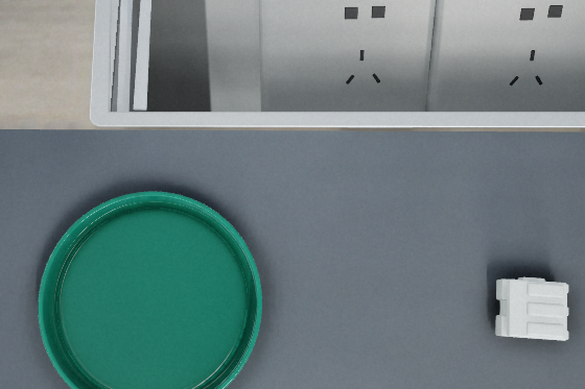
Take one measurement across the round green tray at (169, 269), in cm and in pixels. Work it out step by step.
True size: about 9.2 cm
Edges: (37, 305), (262, 305)
Size in pixels = 262 - 37 = 225 px
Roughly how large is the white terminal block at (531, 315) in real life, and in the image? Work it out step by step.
True size: about 2.4 cm
Edges: (531, 337), (532, 277)
Size in pixels = sqrt((532 - 531)^2 + (337 - 277)^2) = 60 px
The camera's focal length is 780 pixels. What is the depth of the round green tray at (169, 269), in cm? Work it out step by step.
Depth = focal length * true size / size in pixels = 780 * 9.2 / 225 = 31.9 cm
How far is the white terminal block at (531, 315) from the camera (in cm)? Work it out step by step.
Depth = focal length * true size / size in pixels = 780 * 2.4 / 60 = 31.2 cm
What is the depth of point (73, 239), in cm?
33.0
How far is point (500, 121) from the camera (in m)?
0.332
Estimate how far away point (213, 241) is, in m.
0.325
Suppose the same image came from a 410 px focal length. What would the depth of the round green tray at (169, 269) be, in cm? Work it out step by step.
Depth = focal length * true size / size in pixels = 410 * 9.2 / 225 = 16.8 cm
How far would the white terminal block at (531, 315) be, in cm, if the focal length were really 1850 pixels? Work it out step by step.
Depth = focal length * true size / size in pixels = 1850 * 2.4 / 60 = 74.0 cm
